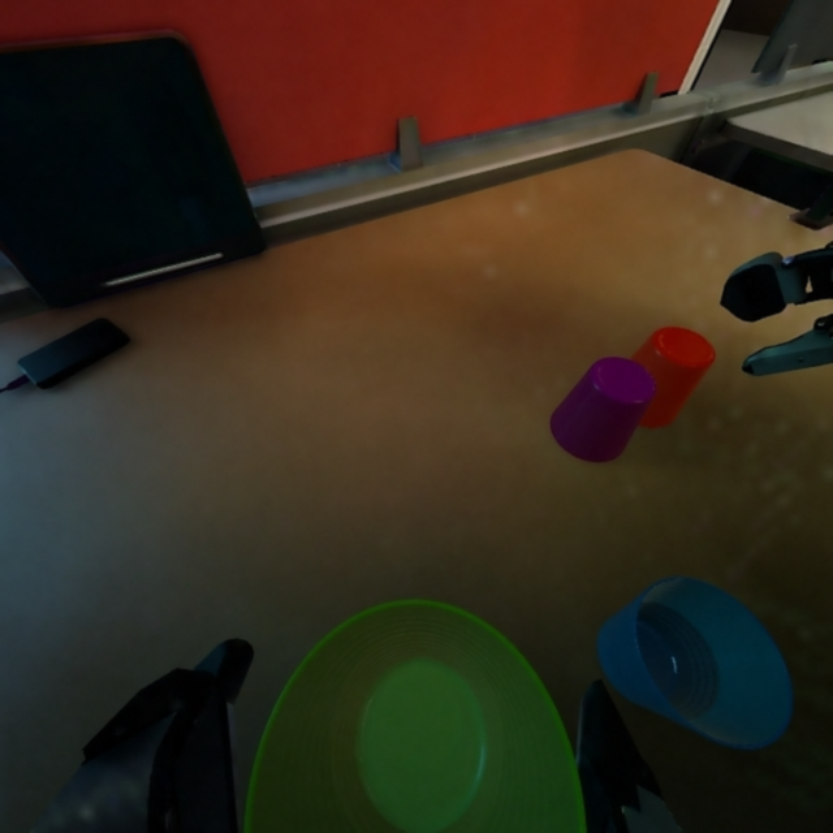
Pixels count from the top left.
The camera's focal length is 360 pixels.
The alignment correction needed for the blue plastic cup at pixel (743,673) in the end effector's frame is 193 millimetres right and 85 millimetres down.
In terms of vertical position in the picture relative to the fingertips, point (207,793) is further down.
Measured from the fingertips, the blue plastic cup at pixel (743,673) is 229 millimetres away.
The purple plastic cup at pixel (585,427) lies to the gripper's right.
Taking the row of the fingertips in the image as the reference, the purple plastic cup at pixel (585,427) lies above it.
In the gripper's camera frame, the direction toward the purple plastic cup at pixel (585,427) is up.
